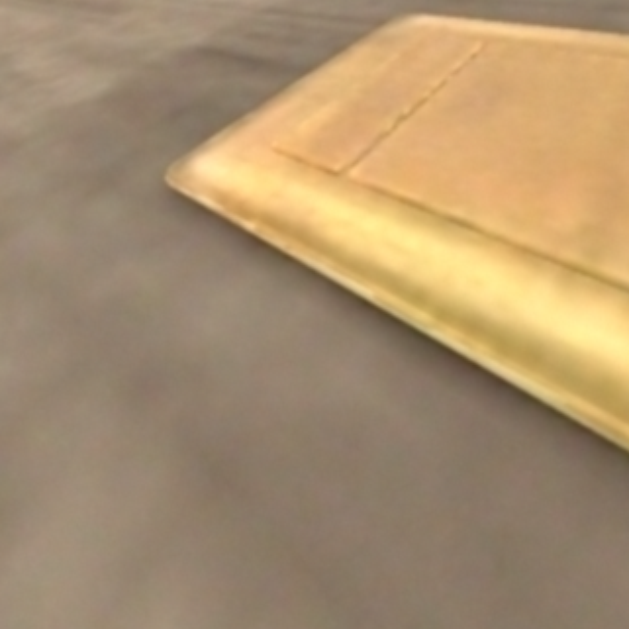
Between pixel (567,479) and pixel (385,159), the one that comes first in depth is pixel (567,479).
Measured from the camera, pixel (69,471) is 2.3 inches away.
From where the picture was taken, pixel (477,563) is about 2.1 inches away.
The depth of pixel (96,240) is 3.2 inches.
